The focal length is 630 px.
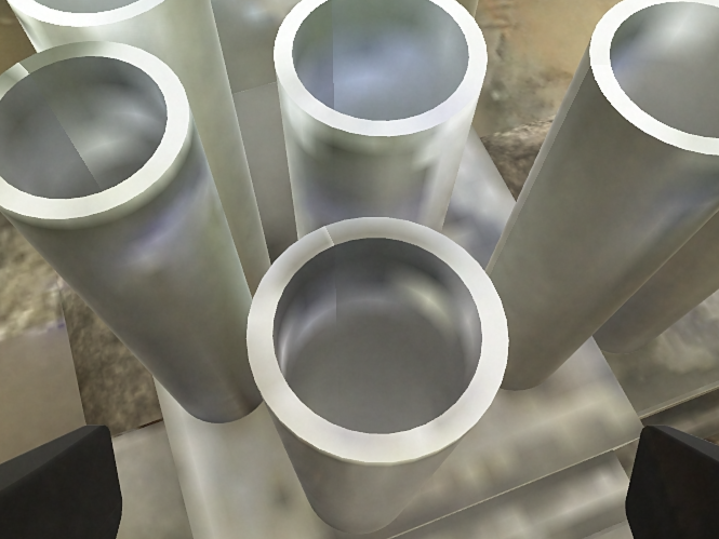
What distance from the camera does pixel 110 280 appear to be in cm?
13.8

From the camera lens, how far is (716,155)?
0.12 metres

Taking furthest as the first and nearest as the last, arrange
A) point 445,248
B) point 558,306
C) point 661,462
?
1. point 558,306
2. point 445,248
3. point 661,462

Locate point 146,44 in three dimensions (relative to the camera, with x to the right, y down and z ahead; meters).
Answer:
(-0.049, -0.051, 0.145)

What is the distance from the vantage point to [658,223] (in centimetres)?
14.7

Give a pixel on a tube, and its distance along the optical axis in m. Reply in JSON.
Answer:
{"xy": [391, 335], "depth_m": 0.156}

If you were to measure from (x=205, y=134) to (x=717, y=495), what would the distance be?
154 mm

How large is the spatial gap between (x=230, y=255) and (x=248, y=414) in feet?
0.37

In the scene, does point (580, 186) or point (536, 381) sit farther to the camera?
point (536, 381)

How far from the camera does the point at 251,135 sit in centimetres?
33.2

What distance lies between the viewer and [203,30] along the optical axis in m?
0.16

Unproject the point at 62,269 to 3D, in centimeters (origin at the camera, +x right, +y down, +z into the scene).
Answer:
(-6.5, 0.0, 13.7)

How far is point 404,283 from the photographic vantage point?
0.13 metres

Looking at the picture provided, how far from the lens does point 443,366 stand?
14.2 centimetres

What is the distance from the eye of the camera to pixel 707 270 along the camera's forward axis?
24.8 cm

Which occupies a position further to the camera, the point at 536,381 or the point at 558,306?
the point at 536,381

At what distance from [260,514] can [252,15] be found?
0.905 feet

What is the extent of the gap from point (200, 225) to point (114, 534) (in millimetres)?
77
